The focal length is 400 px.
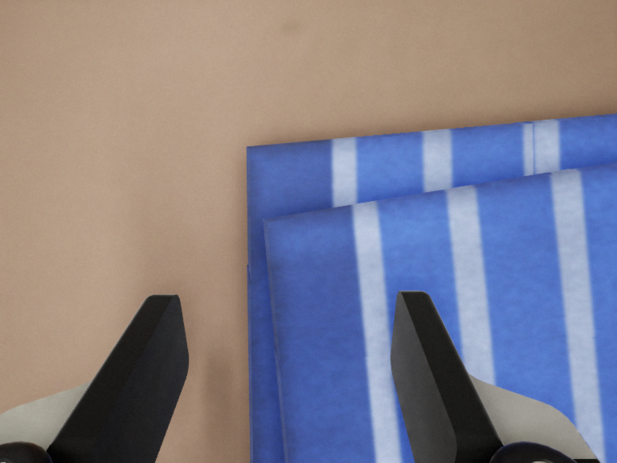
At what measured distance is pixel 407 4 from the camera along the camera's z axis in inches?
4.51

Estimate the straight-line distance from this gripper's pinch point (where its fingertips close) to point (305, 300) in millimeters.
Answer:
14

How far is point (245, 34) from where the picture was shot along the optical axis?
4.57 inches

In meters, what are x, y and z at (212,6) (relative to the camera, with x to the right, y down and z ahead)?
(-0.028, -0.065, 0.117)

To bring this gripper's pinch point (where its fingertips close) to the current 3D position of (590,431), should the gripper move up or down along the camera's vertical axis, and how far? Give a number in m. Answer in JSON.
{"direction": "down", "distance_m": 0.031}

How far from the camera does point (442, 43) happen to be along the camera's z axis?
0.114m

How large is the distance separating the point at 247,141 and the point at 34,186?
6.4 cm

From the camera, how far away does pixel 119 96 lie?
0.117 metres

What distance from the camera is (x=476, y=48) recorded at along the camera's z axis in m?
0.114

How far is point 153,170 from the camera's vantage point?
0.117m

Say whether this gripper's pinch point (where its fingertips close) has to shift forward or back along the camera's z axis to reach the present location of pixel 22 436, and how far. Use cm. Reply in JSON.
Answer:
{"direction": "back", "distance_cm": 3.6}

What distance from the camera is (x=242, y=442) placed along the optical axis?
0.377ft

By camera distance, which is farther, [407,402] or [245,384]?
[245,384]

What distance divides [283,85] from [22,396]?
118mm

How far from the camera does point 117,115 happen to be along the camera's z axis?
0.117m

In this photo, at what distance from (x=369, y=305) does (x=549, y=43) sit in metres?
0.090

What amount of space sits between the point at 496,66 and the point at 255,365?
10.8 centimetres

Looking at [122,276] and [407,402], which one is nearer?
[407,402]

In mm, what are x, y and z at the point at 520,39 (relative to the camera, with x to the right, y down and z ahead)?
(60, -54, 113)

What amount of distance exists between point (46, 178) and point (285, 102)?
0.241 ft

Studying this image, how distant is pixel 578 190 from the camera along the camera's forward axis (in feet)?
0.338

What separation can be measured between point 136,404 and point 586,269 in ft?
0.353

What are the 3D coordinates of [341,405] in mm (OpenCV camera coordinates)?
(8, 45, 105)

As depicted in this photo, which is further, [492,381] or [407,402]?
[492,381]

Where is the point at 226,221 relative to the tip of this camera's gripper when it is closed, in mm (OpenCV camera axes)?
(-19, -23, 24)
